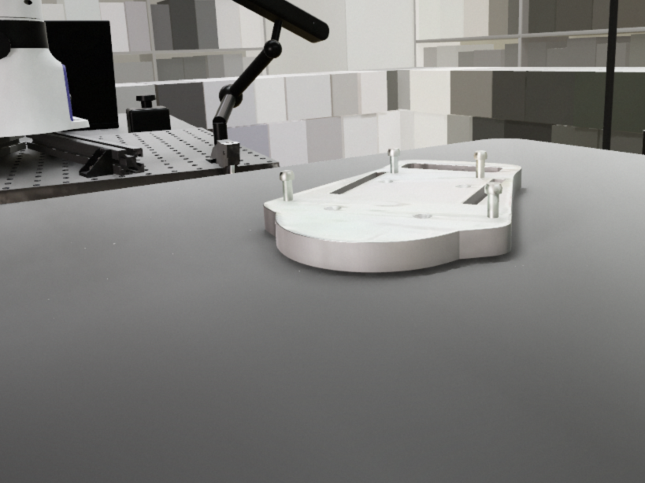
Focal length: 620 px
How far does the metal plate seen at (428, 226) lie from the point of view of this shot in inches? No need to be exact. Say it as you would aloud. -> Sixteen inches
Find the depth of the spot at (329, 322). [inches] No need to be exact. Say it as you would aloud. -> Twelve inches
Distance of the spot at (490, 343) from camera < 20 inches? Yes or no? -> Yes
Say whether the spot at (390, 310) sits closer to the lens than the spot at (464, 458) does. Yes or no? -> No
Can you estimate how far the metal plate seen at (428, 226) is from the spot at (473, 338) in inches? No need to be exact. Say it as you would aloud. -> Five inches
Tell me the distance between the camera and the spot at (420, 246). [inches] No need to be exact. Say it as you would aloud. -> Fifteen inches
